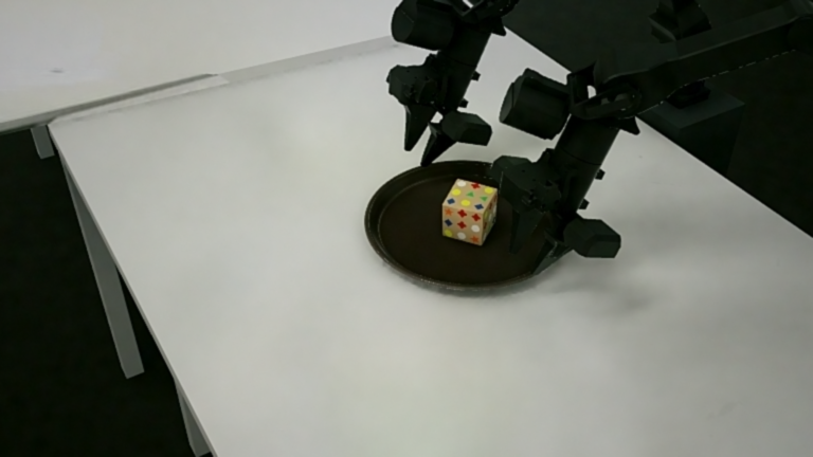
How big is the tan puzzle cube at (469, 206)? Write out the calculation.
Actual size: about 7.7 cm
Edge pixels: (461, 239), (476, 183)
Size in the image = sqrt((476 - 461)^2 + (239 - 183)^2) = 58 px
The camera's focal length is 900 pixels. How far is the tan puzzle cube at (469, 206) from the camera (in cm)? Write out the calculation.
Depth = focal length * actual size / size in the image = 900 * 7.7 / 58 = 119.5 cm
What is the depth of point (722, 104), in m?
1.416
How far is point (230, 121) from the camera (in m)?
1.420
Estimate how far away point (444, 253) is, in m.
1.169
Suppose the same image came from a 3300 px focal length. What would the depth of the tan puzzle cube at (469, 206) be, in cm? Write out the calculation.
Depth = focal length * actual size / size in the image = 3300 * 7.7 / 58 = 438.1 cm
